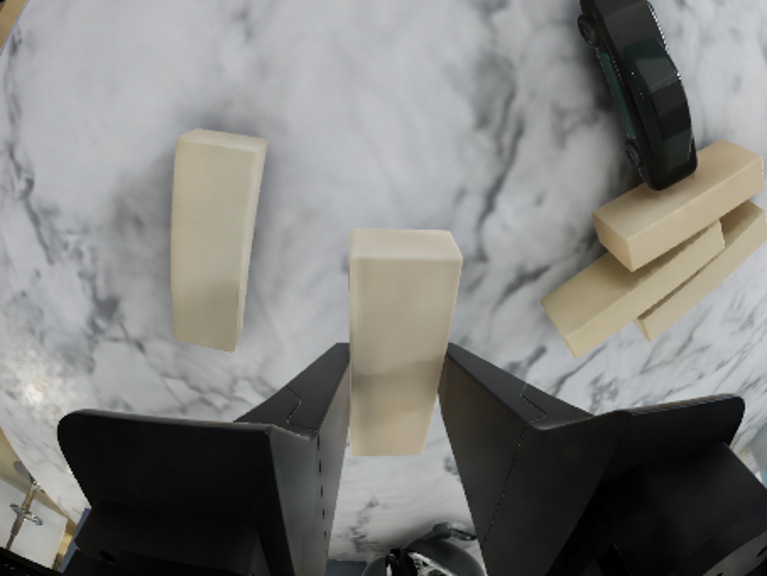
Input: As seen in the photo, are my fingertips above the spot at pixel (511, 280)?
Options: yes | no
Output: no
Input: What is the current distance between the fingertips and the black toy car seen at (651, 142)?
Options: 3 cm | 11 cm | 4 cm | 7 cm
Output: 11 cm
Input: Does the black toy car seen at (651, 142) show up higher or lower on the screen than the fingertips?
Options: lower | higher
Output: higher
